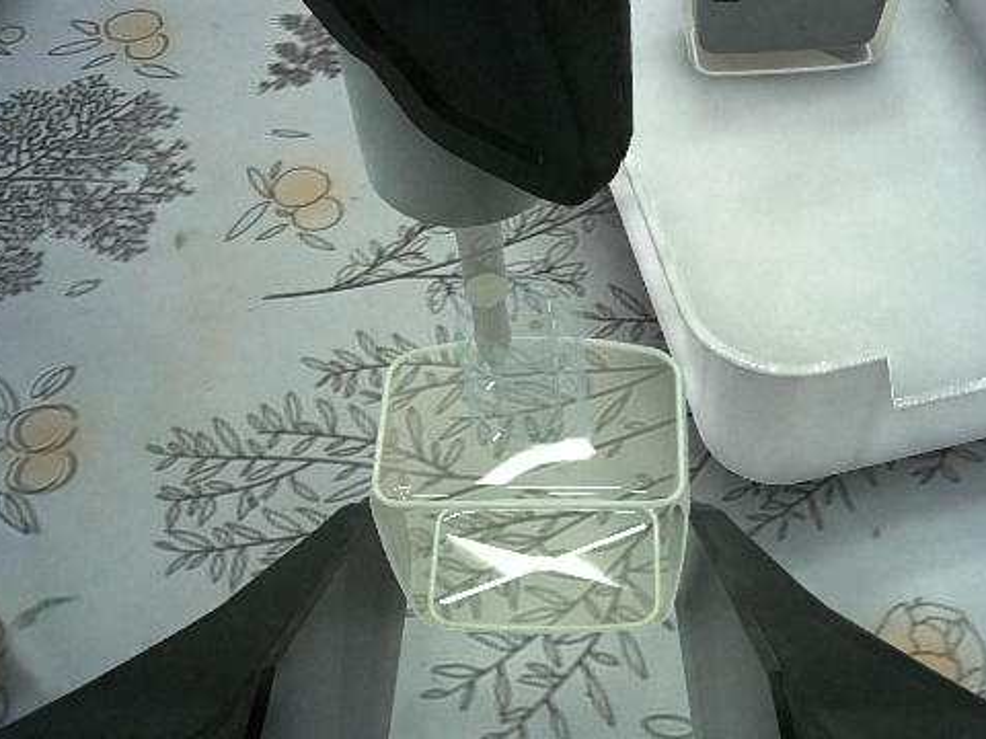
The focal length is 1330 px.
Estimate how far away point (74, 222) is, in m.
0.24
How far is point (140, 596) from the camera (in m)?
0.19
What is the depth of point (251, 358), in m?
0.22
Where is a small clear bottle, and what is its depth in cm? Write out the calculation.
Location: (510, 520)
Endpoints: (374, 453), (687, 453)
Span in the image = 687 - 374 = 313 px
Real span ~ 3.0 cm
Distance from the camera = focal length * real span / span in the image = 1330 * 3.0 / 313 = 12.7 cm
